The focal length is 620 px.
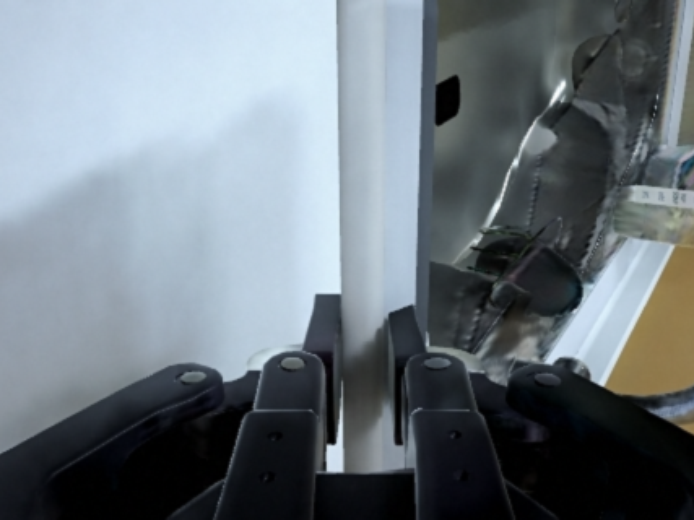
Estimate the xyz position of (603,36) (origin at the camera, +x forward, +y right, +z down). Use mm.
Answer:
(1031, 432, -376)

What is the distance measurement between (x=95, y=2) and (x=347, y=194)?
0.465 ft

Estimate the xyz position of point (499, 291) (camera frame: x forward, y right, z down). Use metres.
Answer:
(0.682, 0.169, 0.035)

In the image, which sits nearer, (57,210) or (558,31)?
(57,210)

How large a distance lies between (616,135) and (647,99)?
10.0 cm

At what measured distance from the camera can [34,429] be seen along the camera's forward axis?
23.1 cm

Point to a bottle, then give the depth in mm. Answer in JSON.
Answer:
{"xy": [660, 225], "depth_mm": 917}

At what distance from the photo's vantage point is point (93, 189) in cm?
23.0

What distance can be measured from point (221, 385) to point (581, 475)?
0.067 m

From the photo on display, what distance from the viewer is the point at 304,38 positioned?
0.302m

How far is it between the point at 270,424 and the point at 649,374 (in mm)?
894

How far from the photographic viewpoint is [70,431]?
0.099 meters

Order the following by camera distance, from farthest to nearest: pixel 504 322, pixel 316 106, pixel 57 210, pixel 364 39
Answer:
1. pixel 504 322
2. pixel 316 106
3. pixel 57 210
4. pixel 364 39

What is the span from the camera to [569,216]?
973 millimetres

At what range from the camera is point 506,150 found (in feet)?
3.449

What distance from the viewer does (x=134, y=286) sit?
0.830 feet

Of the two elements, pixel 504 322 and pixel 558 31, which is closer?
pixel 504 322

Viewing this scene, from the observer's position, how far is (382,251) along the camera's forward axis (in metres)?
0.141
